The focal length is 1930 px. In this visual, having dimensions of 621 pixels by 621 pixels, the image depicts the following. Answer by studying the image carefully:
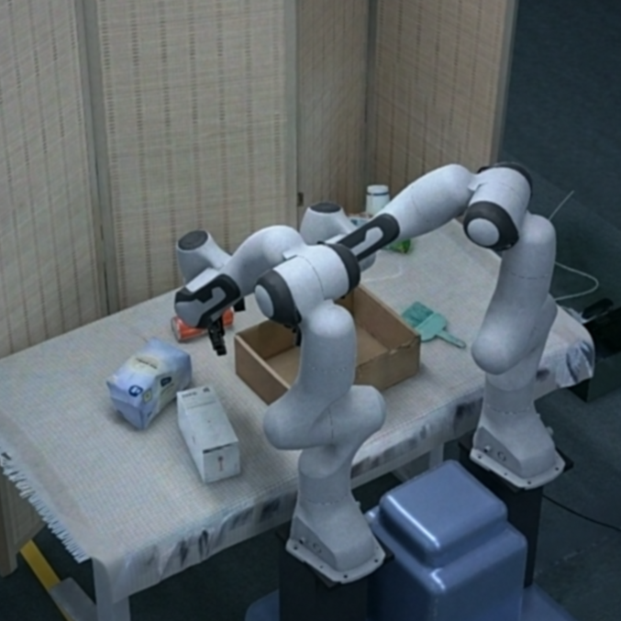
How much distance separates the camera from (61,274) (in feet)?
15.715

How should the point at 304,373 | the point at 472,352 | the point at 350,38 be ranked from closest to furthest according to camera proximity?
the point at 304,373 → the point at 472,352 → the point at 350,38

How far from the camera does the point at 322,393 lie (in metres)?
3.808

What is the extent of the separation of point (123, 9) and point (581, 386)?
6.154 feet

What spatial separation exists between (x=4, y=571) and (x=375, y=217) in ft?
5.370

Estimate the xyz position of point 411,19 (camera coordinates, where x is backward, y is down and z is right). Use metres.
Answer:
(-5.014, -0.757, 0.263)

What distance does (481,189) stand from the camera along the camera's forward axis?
155.08 inches

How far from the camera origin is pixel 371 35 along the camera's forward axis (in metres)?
5.167

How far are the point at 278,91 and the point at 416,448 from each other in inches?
37.46

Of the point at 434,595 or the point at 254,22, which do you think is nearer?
the point at 434,595

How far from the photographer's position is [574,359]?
4665 millimetres

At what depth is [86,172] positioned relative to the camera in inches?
186.27

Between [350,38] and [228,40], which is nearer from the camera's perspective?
[228,40]

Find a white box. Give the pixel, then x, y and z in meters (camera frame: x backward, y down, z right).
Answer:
(219, 460), at (-4.249, 0.330, -0.200)

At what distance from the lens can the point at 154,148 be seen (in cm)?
476.1

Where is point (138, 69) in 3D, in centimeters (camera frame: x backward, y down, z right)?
(-461.0, -57.7, -41.2)

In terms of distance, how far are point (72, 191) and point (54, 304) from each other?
30.0 cm

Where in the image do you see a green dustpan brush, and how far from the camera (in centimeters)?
(431, 323), 469.9 centimeters

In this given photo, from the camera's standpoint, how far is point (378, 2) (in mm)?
5089
